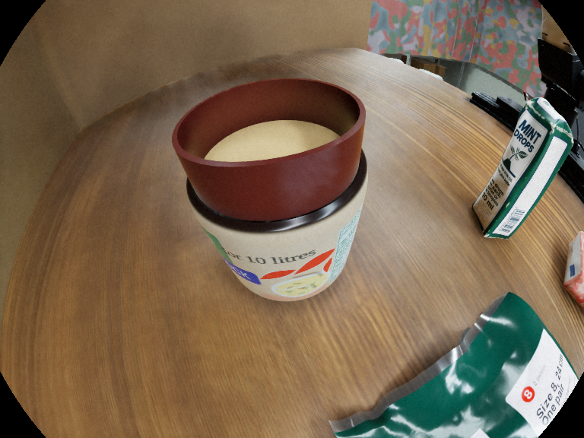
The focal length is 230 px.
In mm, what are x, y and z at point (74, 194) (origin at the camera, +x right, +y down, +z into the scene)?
(-275, -31, 192)

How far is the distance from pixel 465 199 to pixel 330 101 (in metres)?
0.140

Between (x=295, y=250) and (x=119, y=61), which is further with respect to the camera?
(x=119, y=61)

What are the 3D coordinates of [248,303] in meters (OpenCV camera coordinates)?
(-0.022, 0.044, 0.110)

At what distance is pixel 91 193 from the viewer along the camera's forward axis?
185 millimetres

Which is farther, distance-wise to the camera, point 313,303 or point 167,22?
point 167,22

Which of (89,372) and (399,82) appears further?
(399,82)

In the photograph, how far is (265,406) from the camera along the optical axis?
0.077 metres

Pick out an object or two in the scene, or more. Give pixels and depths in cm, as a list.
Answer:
- jar (281, 163): 4.5 cm

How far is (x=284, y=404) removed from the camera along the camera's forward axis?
0.078 meters

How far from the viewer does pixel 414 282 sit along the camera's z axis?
108mm

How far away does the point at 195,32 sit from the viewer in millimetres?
350

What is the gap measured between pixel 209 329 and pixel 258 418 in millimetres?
51

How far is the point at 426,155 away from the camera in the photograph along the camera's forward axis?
0.174 meters

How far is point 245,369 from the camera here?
89 millimetres

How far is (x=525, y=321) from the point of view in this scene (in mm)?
70

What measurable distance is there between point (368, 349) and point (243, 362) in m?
0.059

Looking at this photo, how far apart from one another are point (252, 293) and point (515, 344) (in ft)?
0.492
